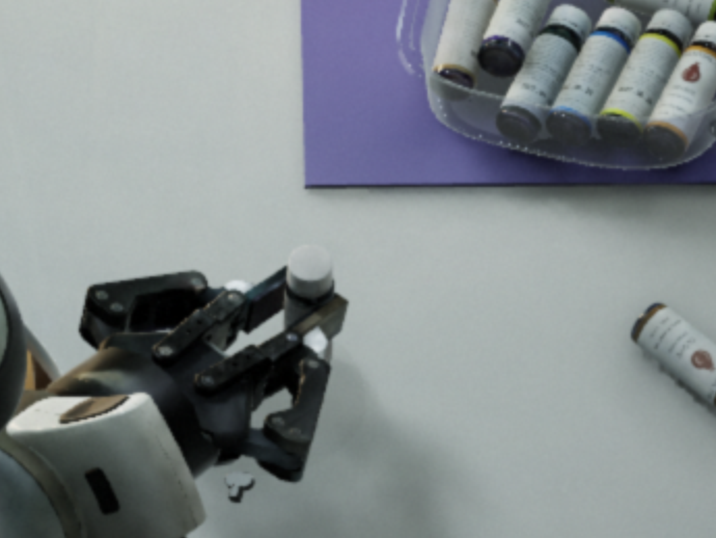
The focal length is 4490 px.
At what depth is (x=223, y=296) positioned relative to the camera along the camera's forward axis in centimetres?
208.6

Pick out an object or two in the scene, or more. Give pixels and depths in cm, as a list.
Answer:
- white small bottle (546, 69): 226.1 cm

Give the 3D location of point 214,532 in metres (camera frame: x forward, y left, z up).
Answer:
(2.134, 0.068, -0.125)

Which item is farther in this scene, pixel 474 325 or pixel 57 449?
pixel 474 325

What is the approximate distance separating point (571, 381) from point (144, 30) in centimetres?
30.4

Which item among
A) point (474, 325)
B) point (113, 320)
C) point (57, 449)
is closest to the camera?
point (57, 449)

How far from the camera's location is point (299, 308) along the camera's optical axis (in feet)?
6.89

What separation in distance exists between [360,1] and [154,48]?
11.0 centimetres

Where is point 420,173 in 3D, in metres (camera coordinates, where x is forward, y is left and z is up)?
(2.254, -0.031, 0.048)

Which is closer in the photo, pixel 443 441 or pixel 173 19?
pixel 443 441

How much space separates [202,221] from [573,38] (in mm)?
212

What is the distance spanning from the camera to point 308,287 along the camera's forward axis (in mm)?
2088

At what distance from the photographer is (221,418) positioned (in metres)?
2.03

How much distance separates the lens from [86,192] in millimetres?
2250

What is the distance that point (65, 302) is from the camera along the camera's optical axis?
2211 mm

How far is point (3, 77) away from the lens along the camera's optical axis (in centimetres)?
229.1

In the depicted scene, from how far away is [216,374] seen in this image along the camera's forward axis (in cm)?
204.0

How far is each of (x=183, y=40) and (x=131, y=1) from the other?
3.8 centimetres
